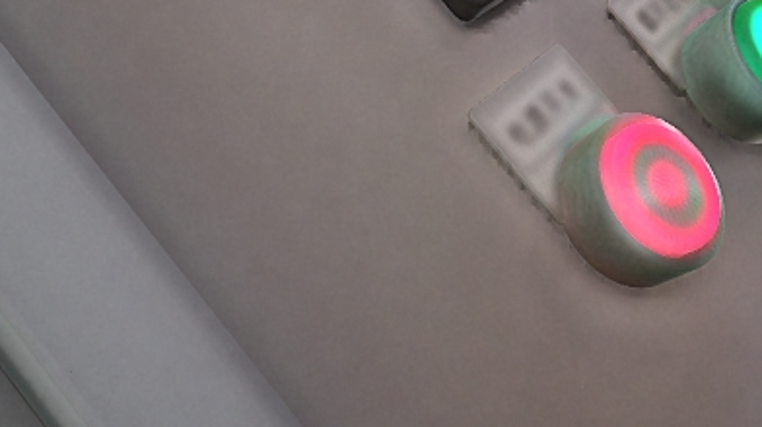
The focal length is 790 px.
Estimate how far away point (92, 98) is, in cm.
11.3
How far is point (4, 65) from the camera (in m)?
0.110
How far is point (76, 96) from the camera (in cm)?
11.2
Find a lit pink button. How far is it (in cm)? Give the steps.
Pixel: (658, 175)
Edges: (629, 126), (691, 251)
Span in pixels = sqrt((691 - 629)^2 + (251 - 126)^2) = 140 px
True span: about 2.4 cm
Depth = focal length * true span / span in pixels = 790 * 2.4 / 140 = 13.5 cm
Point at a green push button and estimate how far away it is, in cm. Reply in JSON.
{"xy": [757, 32], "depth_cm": 16.3}
